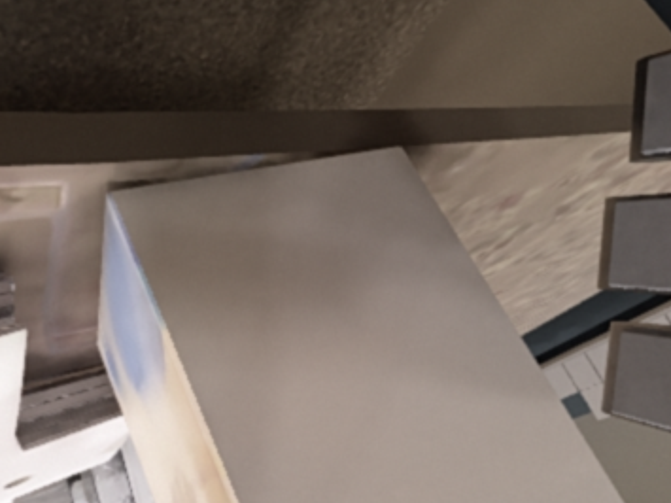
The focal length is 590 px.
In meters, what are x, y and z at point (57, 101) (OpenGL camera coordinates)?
(-0.505, 0.272, -1.036)

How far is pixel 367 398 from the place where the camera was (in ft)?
0.529

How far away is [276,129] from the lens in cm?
20.0

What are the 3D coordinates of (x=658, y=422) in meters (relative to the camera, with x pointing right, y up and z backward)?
(0.090, -0.050, -0.182)

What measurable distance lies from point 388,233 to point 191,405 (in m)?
0.089

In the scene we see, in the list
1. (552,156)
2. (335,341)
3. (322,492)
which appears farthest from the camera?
(552,156)

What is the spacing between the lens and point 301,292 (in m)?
0.171

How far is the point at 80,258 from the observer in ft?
0.622

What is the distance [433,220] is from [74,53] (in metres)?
0.955

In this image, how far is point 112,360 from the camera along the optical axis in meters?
0.224

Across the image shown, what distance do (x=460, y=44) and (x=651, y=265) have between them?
4.727ft

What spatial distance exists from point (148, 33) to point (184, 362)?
100.8 centimetres

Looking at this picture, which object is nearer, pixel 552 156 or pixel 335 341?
pixel 335 341

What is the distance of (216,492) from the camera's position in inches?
5.49

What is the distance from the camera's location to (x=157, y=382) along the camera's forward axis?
16.5cm

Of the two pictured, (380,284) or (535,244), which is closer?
(380,284)

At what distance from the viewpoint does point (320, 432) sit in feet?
0.491

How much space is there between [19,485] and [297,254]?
20.8cm

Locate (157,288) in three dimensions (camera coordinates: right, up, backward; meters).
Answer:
(-0.048, -0.010, -0.152)

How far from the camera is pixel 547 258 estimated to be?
532mm

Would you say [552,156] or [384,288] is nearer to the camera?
[384,288]

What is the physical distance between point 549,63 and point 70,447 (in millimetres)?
1828

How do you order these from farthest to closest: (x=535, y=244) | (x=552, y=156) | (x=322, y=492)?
(x=535, y=244) → (x=552, y=156) → (x=322, y=492)
